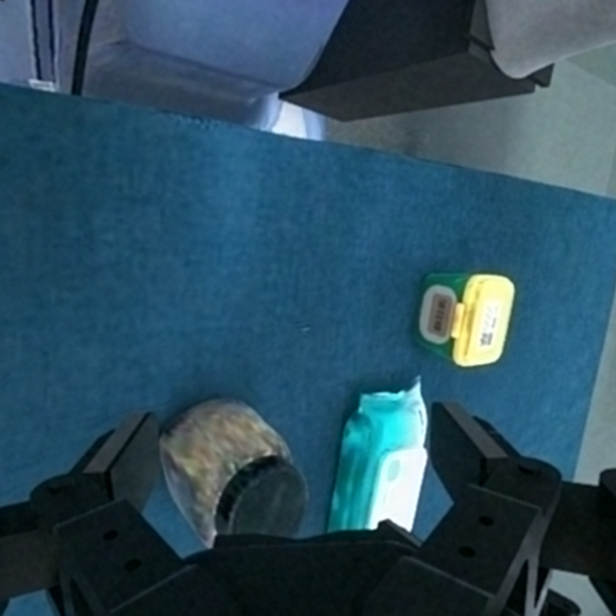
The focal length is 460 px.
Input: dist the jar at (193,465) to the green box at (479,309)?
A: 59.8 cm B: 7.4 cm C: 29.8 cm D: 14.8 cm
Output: C
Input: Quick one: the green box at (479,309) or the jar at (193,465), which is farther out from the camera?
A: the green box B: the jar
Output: A
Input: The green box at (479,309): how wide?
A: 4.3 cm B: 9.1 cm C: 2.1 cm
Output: B
